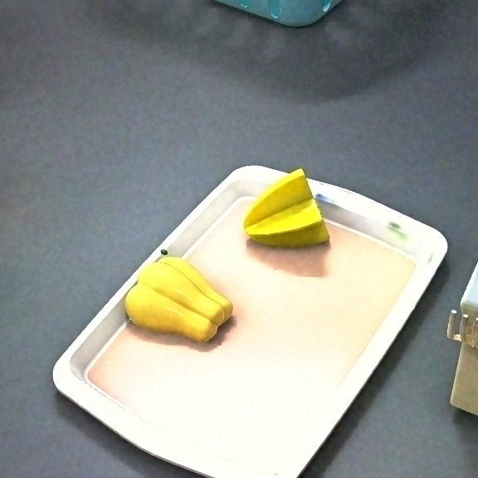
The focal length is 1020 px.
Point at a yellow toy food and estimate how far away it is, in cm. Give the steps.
Pixel: (287, 211)
Edges: (246, 232), (316, 203)
Size in the image = sqrt((316 - 246)**2 + (232 - 203)**2) = 76 px
Physical size ~ 4.7 cm
Depth = focal length * physical size / size in the image = 1020 * 4.7 / 76 = 63.1 cm
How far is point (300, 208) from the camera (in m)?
0.613
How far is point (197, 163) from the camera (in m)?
0.704
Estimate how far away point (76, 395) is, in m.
0.550
